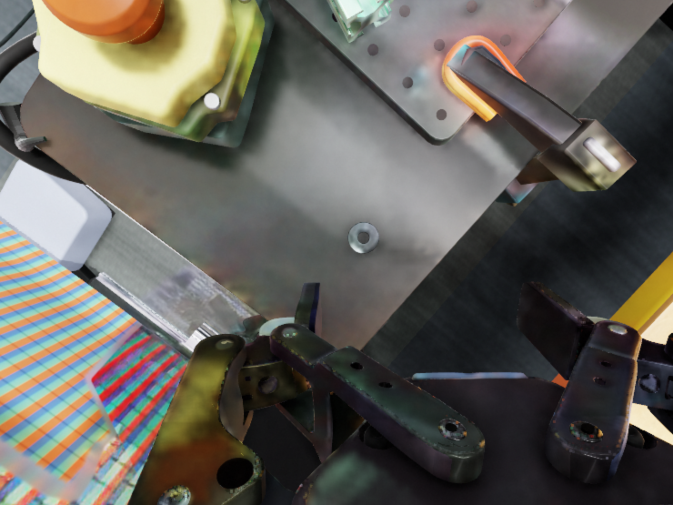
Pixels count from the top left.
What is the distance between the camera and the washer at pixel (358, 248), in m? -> 0.225m
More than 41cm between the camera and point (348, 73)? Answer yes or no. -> no
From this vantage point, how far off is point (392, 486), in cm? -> 6.7cm
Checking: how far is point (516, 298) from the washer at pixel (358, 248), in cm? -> 102.5cm
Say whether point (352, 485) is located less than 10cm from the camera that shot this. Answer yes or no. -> yes
